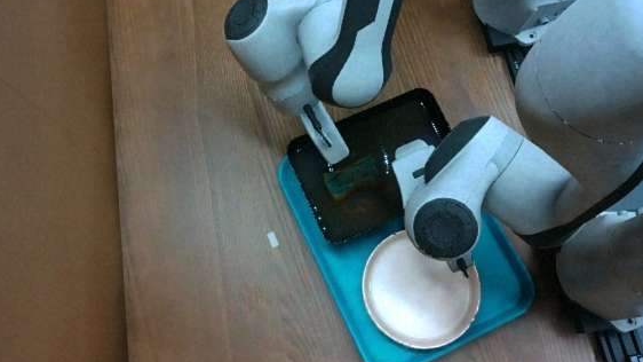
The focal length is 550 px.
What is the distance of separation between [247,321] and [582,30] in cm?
70.1

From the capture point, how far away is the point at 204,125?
1.001 m

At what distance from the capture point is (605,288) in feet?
2.553

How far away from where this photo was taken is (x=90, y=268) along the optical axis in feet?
2.664

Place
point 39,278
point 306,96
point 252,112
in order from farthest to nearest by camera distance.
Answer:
point 252,112
point 306,96
point 39,278

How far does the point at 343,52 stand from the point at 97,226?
507mm

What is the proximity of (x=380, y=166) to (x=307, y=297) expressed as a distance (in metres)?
0.249

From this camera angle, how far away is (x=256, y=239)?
36.94 inches

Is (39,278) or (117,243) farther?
(117,243)

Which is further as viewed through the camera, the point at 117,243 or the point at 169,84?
the point at 169,84

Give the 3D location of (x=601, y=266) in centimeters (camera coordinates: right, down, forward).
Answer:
(38.3, 11.6, 76.6)

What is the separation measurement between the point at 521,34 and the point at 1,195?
2.833ft

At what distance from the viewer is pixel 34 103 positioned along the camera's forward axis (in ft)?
2.326

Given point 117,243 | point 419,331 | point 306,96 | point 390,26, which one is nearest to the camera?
point 390,26

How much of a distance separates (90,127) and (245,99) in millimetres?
277

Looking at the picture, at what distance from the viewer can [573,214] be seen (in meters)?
0.562

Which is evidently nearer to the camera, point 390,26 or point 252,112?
point 390,26

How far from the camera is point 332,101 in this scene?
25.70 inches

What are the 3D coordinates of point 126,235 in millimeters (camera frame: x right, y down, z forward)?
(-340, 94, 944)

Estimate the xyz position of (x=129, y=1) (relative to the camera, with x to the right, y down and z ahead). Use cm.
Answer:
(-38.8, -36.3, 108.1)

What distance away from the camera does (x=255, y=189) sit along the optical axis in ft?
3.163

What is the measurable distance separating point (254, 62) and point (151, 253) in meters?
0.427

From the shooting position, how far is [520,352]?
88.1 cm
